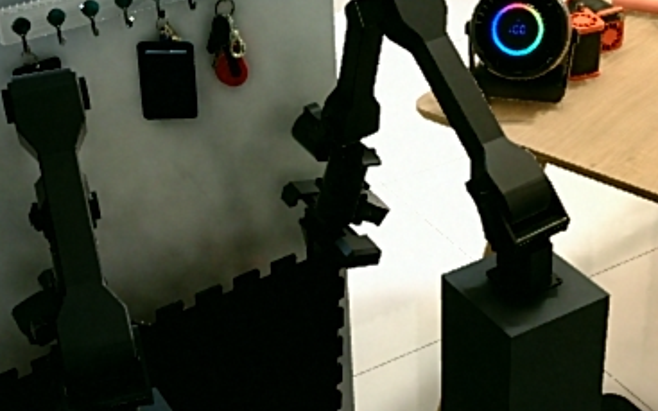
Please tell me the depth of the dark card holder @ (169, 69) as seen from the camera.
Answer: 5.2 ft.
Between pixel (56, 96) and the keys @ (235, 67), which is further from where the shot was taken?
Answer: The keys @ (235, 67).
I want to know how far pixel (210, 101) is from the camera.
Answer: 5.5 ft.
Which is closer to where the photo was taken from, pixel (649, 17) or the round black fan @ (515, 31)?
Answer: The round black fan @ (515, 31).
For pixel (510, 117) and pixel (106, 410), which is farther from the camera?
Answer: Pixel (510, 117).
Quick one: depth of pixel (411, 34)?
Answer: 4.5 ft.
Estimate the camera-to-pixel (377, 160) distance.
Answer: 5.3 ft.
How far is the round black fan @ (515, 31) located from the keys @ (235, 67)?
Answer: 1.5 ft.
